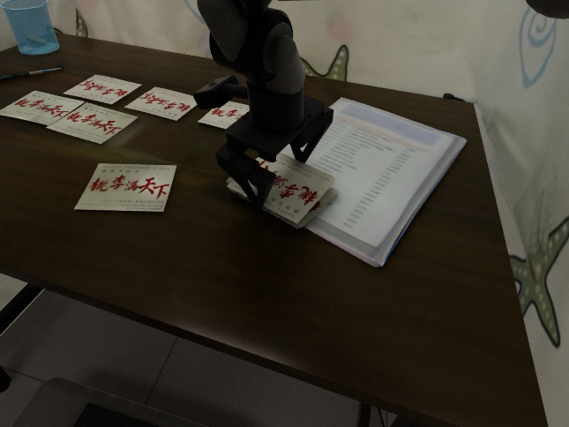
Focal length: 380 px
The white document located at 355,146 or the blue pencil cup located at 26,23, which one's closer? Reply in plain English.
Going with the white document.
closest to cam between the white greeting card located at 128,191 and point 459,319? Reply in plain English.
Point 459,319 is nearer the lens.
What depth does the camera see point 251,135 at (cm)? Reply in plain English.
It's about 38.5 cm away.
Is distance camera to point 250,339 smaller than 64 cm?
Yes
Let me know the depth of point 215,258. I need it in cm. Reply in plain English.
The camera is 41.8 cm from point 215,258.
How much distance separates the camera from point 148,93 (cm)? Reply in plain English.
I'd estimate 67.7 cm.
